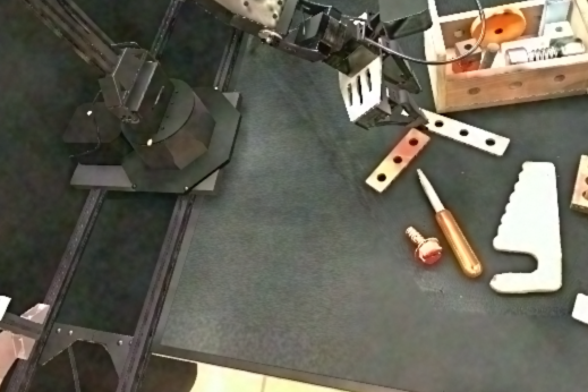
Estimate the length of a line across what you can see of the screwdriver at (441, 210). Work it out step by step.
Actual size ≈ 15.4 cm
Edges: (419, 168), (476, 276)
Size in pixels = sqrt((476 - 419)^2 + (276 - 168)^2) = 122 px
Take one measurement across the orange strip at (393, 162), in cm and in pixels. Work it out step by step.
Actual size ≈ 11.1 cm
Edges: (372, 187), (422, 132)
Size in pixels = sqrt((422 - 372)^2 + (187 - 132)^2) = 74 px
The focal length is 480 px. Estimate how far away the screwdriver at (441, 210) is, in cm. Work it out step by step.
Distance from the camera = focal length * actual size / size in pixels = 480 * 15.4 / 122 = 60.6 cm
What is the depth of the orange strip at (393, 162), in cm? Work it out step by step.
Distance from the camera = focal length * actual size / size in pixels = 480 * 11.1 / 74 = 72.0 cm
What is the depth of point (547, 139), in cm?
63.9
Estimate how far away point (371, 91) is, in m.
0.519
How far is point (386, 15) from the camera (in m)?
0.488
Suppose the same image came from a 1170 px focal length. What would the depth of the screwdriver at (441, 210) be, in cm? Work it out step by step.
Distance from the camera = focal length * actual size / size in pixels = 1170 * 15.4 / 122 = 147.7 cm
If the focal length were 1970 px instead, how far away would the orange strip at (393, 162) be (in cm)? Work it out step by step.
Distance from the camera = focal length * actual size / size in pixels = 1970 * 11.1 / 74 = 295.5 cm
